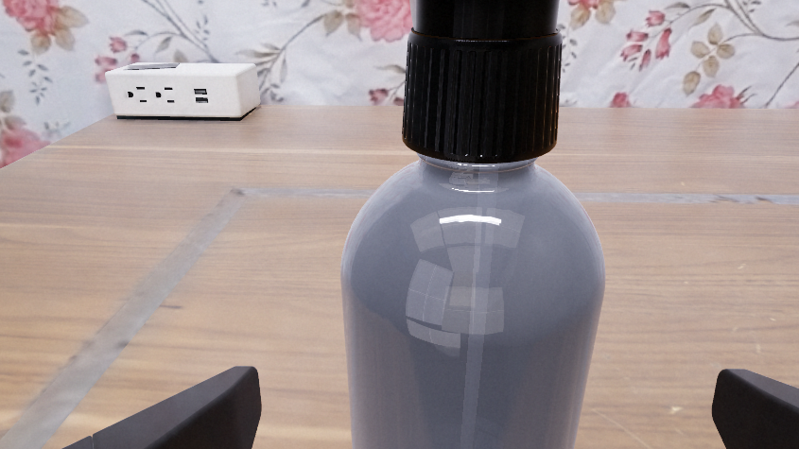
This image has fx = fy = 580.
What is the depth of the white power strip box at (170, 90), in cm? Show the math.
Physical span ≈ 15.2 cm
Edge pixels: (108, 90), (258, 92)
Apparent span = √((258 − 108)² + (92 − 90)²) = 150 px
Distance from the camera = focal length × physical span ÷ apparent span = 580 × 15.2 ÷ 150 = 58.8 cm
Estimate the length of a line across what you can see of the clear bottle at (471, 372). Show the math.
Physical span ≈ 5.6 cm
Edge pixels: (345, 372), (588, 372)
Apparent span = 588 − 345 = 243 px
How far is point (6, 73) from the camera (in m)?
0.641
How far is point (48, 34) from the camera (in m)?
0.637
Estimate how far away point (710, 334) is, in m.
0.272
